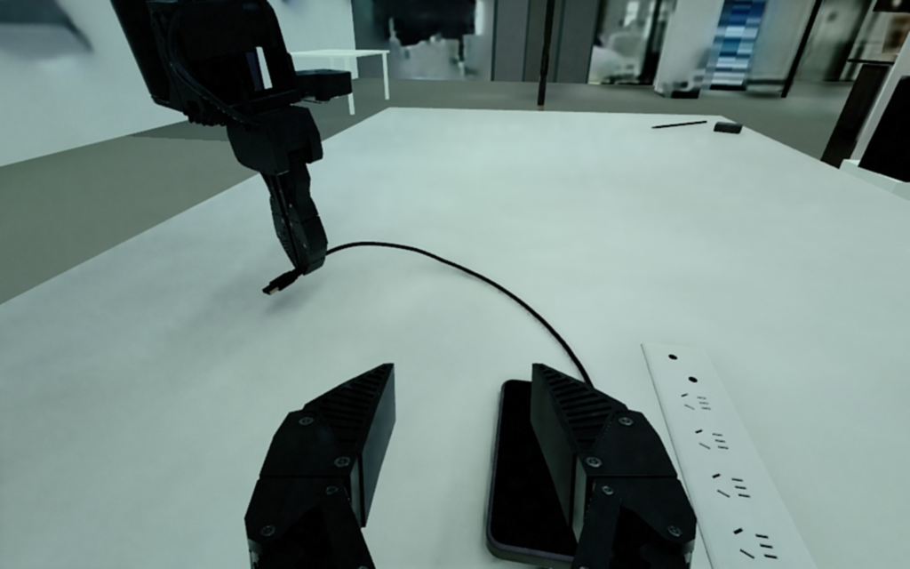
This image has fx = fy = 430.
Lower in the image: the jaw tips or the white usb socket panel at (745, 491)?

the white usb socket panel at (745, 491)

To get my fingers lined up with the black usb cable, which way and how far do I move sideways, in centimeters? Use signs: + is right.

12.2

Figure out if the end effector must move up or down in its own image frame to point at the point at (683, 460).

down

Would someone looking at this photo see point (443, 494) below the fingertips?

yes

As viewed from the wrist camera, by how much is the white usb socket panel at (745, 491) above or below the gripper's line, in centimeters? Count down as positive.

12.4

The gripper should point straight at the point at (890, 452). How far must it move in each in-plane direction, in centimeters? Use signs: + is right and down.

[34.5, 11.7]

